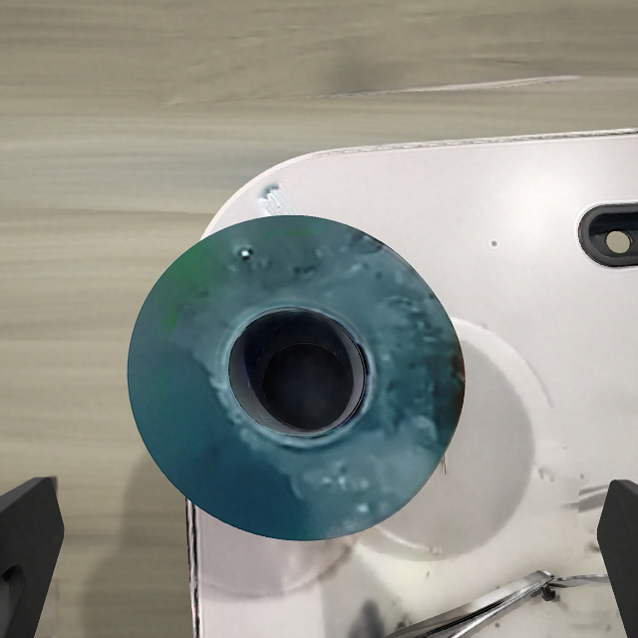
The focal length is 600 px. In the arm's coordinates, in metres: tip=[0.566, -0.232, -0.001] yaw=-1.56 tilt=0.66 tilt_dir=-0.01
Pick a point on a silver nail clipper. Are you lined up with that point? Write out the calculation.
Silver nail clipper: pixel (508, 593)
Going straight down, the gripper lands at: (326, 490)
Error right in the picture ≈ 0.060 m
Error up in the picture ≈ -0.037 m
Picture right, in the arm's axes = (cos(yaw), sin(yaw)) = (cos(-1.56), sin(-1.56)) = (0.011, -1.000)
Picture up, in the arm's axes = (-sin(yaw), cos(yaw)) = (1.000, 0.011)
Move = error right × picture right + error up × picture up = 0.060 × (0.011, -1.000) + (-0.037) × (1.000, 0.011) = (-0.036, -0.060) m
Target = tip + move = (0.566, -0.232) + (-0.036, -0.060) = (0.530, -0.292) m
Distance to move = √((-0.036)² + (-0.060)²) = 0.070 m
Lined up (within 0.02 m)? 0.070 ≥ 0.02, so no
